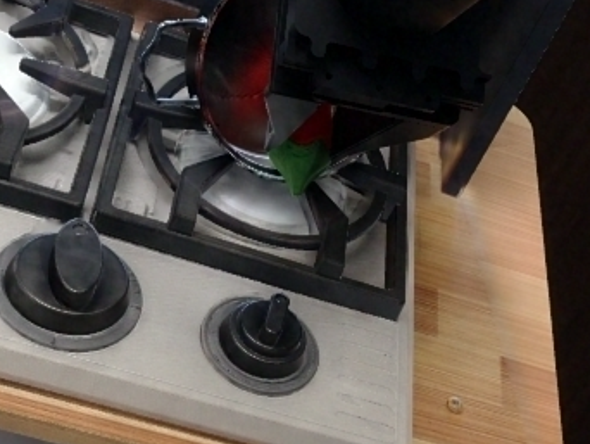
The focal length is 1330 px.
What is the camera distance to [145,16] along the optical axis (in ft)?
2.226

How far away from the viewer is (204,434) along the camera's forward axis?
0.507 metres

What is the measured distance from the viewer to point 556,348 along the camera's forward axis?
1062mm

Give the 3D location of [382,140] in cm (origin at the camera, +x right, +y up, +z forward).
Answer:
(3.6, 3.3, 54.1)

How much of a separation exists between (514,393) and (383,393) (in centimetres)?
7.5

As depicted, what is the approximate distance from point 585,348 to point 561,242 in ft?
0.395

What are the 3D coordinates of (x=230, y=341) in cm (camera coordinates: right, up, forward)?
(-2.5, -4.6, 51.9)

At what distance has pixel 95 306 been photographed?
0.504m

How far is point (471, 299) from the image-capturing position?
0.614 metres

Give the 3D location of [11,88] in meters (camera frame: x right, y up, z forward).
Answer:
(-0.122, 0.057, 0.580)

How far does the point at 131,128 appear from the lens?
590mm

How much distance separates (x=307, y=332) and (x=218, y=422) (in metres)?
0.061

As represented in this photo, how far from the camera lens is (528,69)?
0.610m

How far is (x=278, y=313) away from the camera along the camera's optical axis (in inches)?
20.41

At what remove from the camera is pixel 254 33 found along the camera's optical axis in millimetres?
587
